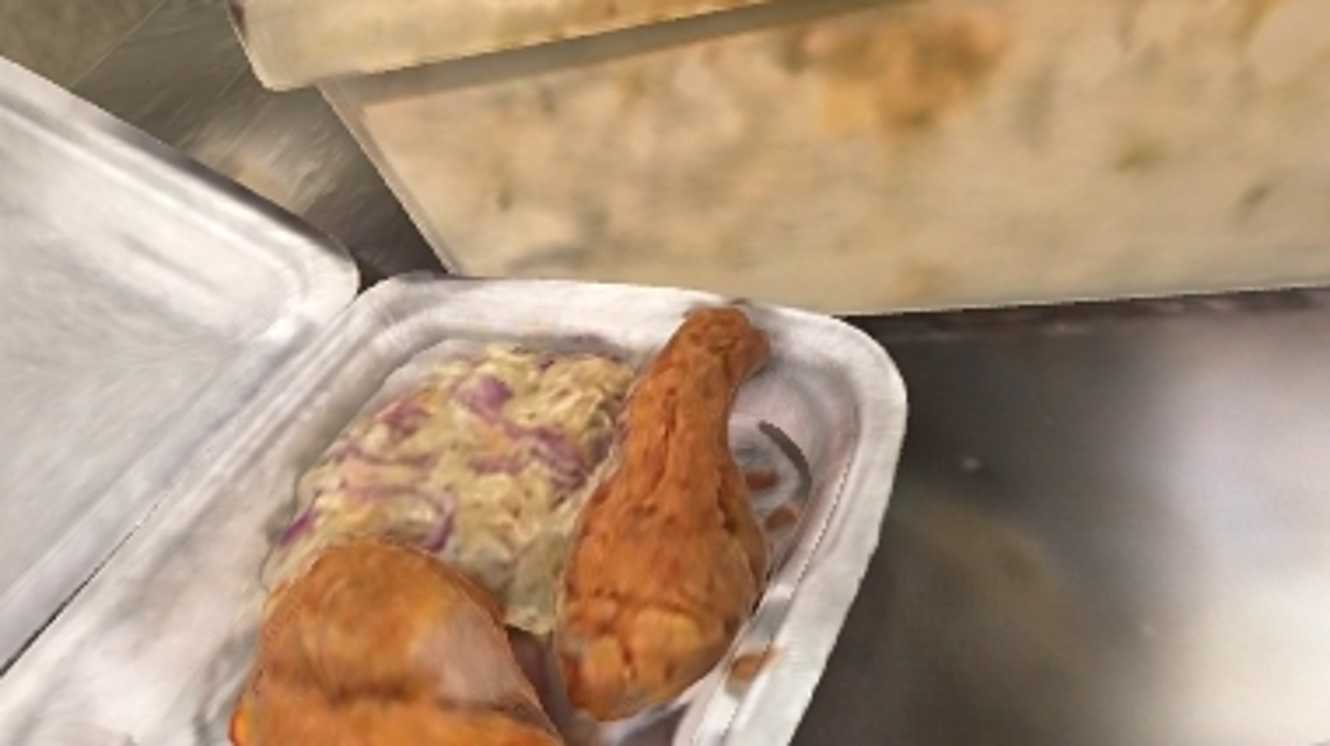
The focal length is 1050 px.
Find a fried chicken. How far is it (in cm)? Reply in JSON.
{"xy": [673, 467], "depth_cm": 23.7}
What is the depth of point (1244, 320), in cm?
28.8
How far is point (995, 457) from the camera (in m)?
0.278
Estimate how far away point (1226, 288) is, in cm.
28.9
